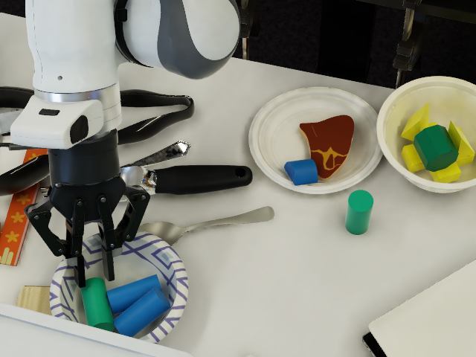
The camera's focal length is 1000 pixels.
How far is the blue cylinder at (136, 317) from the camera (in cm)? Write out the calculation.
Real size: about 6.3 cm
Edge pixels: (119, 331), (165, 295)
Apparent size = sqrt((165 - 119)^2 + (331 - 295)^2) = 58 px
Distance = focal length * real size / apparent size = 1000 * 6.3 / 58 = 108.6 cm
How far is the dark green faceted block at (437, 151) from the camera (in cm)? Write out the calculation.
Real size: about 5.5 cm
Edge pixels: (425, 127), (445, 168)
Apparent size = sqrt((445 - 425)^2 + (168 - 127)^2) = 46 px
Distance = focal length * real size / apparent size = 1000 * 5.5 / 46 = 119.6 cm
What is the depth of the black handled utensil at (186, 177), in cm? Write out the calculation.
Real size: about 3.5 cm
Edge pixels: (186, 165), (186, 194)
Apparent size = 194 - 165 = 29 px
Distance = focal length * real size / apparent size = 1000 * 3.5 / 29 = 120.7 cm
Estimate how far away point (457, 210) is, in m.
1.172
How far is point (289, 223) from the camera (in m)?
1.170
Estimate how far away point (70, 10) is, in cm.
96.5
